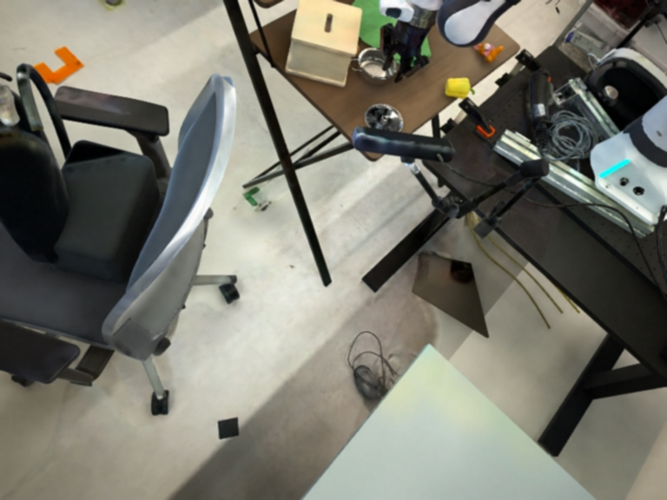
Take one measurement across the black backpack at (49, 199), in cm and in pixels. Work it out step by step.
Physical size ≈ 27.9 cm
Endpoints: (15, 243), (95, 142)
Apparent size = √((95 − 15)² + (243 − 142)²) = 129 px
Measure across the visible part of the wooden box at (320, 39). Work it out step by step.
Physical size ≈ 14.9 cm
Endpoints: (291, 33), (356, 48)
Apparent size = √((356 − 291)² + (48 − 33)²) = 67 px
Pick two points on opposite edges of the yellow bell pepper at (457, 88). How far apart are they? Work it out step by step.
Physical size ≈ 7.4 cm
Endpoints: (445, 88), (473, 88)
Apparent size = 473 − 445 = 28 px
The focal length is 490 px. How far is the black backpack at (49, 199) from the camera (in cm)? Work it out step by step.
Depth = focal length × physical size / apparent size = 490 × 27.9 / 129 = 106.0 cm
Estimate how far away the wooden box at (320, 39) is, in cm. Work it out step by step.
Depth = focal length × physical size / apparent size = 490 × 14.9 / 67 = 109.0 cm
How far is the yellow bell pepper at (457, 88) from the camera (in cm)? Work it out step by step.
Depth = focal length × physical size / apparent size = 490 × 7.4 / 28 = 129.5 cm
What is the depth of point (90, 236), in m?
1.022
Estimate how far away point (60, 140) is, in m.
1.077
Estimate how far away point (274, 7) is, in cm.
223.1
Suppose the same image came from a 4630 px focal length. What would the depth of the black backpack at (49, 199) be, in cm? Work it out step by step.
Depth = focal length × physical size / apparent size = 4630 × 27.9 / 129 = 1001.4 cm
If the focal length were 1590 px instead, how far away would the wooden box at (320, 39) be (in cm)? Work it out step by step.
Depth = focal length × physical size / apparent size = 1590 × 14.9 / 67 = 353.6 cm
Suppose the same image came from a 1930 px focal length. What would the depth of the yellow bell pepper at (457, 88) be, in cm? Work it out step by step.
Depth = focal length × physical size / apparent size = 1930 × 7.4 / 28 = 510.1 cm
